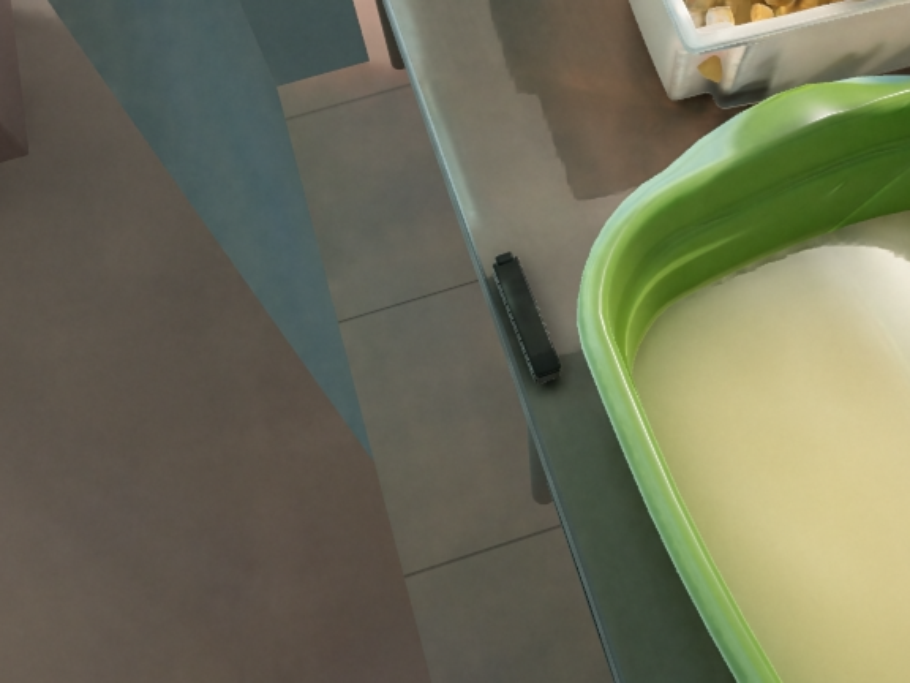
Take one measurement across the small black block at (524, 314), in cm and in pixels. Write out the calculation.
Actual size: about 8.9 cm
Endpoints: (500, 254), (550, 379)
Apparent size = sqrt((550 - 500)^2 + (379 - 254)^2) = 135 px
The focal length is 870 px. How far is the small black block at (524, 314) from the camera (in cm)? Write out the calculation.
Distance from the camera = focal length * actual size / apparent size = 870 * 8.9 / 135 = 57.4 cm
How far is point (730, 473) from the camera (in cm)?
47.5
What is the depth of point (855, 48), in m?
0.59
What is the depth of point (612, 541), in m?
0.51
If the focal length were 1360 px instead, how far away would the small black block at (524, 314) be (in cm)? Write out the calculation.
Distance from the camera = focal length * actual size / apparent size = 1360 * 8.9 / 135 = 89.7 cm
